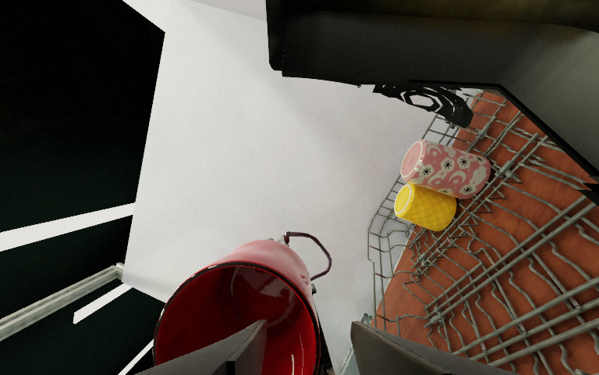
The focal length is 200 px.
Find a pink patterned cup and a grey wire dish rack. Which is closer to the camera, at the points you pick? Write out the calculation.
Pink patterned cup: at (434, 162), depth ≈ 35.4 cm
Grey wire dish rack: at (516, 323), depth ≈ 22.6 cm
Depths: 22.6 < 35.4
Closer to the camera: grey wire dish rack
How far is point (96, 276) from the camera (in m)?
0.794
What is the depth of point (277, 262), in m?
0.123
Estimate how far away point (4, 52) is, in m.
1.016
